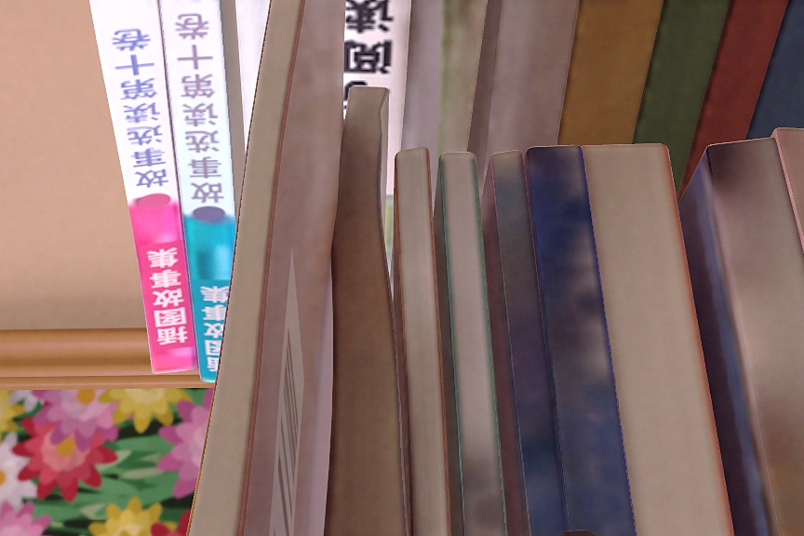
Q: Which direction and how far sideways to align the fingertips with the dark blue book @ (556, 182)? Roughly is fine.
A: right by 5 centimetres
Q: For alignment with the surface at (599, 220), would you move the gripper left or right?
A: right
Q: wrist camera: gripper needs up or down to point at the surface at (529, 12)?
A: up
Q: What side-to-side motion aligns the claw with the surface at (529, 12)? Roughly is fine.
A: right by 7 centimetres
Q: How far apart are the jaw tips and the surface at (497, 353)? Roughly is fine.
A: 10 centimetres
